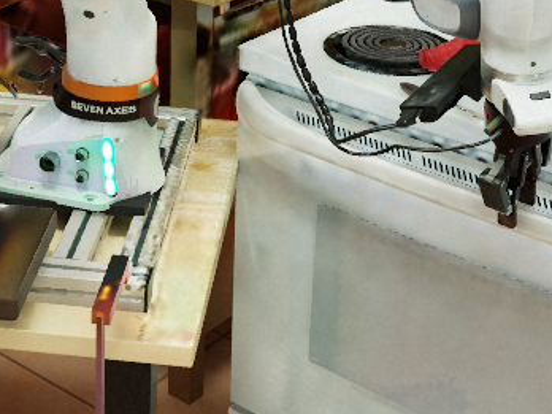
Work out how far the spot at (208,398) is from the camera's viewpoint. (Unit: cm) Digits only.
243
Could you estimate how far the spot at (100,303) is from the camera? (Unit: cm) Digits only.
126
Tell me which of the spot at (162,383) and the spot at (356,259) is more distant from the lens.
spot at (162,383)
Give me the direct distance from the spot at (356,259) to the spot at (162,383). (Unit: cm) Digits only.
91
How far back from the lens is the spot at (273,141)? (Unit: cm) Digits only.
169
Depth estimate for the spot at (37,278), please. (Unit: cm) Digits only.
137
